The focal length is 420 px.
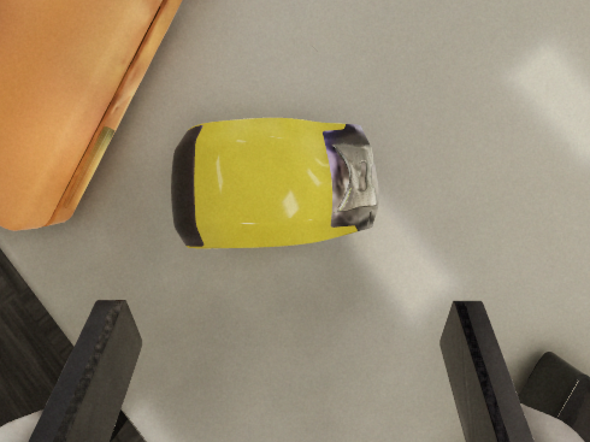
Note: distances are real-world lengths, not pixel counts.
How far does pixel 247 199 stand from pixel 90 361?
0.196ft

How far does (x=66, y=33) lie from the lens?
0.175m

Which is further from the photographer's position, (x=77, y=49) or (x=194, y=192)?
(x=77, y=49)

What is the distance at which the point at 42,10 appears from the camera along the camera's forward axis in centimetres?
17.4

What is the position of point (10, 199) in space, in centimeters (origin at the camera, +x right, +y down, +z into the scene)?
(-12.1, -1.4, 18.4)

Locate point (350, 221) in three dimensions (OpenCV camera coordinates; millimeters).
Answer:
(19, -3, 146)

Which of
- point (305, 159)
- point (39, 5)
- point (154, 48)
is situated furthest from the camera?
point (154, 48)

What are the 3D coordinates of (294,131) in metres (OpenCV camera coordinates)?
(0.000, -0.033, 0.140)

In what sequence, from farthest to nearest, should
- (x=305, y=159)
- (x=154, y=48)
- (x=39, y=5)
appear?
1. (x=154, y=48)
2. (x=39, y=5)
3. (x=305, y=159)

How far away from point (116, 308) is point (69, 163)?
10.9 cm

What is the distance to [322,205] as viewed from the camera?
0.466 ft

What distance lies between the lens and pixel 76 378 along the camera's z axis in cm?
10.3

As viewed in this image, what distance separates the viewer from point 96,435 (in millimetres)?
109

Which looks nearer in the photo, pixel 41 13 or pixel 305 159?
pixel 305 159

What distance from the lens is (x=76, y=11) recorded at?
0.174 metres

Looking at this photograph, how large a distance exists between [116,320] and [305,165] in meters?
0.069

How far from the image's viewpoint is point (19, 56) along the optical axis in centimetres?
17.7

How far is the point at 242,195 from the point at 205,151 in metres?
0.021

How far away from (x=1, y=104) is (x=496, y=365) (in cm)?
20.8

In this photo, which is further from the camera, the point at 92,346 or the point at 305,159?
the point at 305,159

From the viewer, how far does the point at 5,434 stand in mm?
99

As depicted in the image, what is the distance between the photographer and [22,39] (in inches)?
6.92

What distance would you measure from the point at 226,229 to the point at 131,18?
11.3 cm
